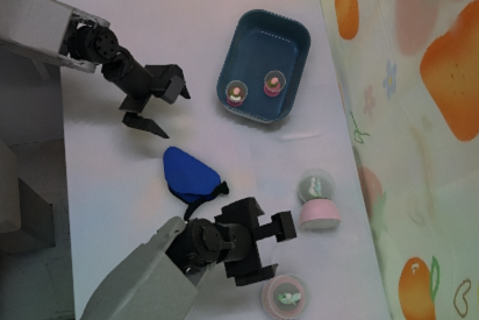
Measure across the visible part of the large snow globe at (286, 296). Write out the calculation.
Real size: about 7.7 cm
Edge pixels: (281, 275), (292, 318)
Apparent size = sqrt((292 - 281)^2 + (318 - 275)^2) = 44 px
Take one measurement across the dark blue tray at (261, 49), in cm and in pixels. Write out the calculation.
Real size: about 16.6 cm
Edge pixels: (226, 54), (301, 78)
Apparent size = sqrt((301 - 226)^2 + (78 - 54)^2) = 79 px
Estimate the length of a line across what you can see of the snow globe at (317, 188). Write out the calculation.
Real size: about 12.0 cm
Edge pixels: (317, 167), (319, 227)
Apparent size = sqrt((319 - 317)^2 + (227 - 167)^2) = 60 px
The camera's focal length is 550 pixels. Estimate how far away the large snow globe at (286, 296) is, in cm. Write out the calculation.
Depth = focal length * real size / apparent size = 550 * 7.7 / 44 = 96.2 cm
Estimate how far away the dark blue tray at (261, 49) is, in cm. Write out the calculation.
Depth = focal length * real size / apparent size = 550 * 16.6 / 79 = 115.6 cm
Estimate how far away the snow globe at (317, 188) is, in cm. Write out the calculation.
Depth = focal length * real size / apparent size = 550 * 12.0 / 60 = 110.0 cm
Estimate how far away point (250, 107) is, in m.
1.203
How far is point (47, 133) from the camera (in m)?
1.866
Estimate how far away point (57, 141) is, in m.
1.620
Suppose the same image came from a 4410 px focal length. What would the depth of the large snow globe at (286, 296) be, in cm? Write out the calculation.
Depth = focal length * real size / apparent size = 4410 * 7.7 / 44 = 771.8 cm
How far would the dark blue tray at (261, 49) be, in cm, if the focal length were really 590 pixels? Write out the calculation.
Depth = focal length * real size / apparent size = 590 * 16.6 / 79 = 124.0 cm
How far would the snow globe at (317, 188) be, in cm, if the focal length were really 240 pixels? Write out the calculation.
Depth = focal length * real size / apparent size = 240 * 12.0 / 60 = 48.0 cm
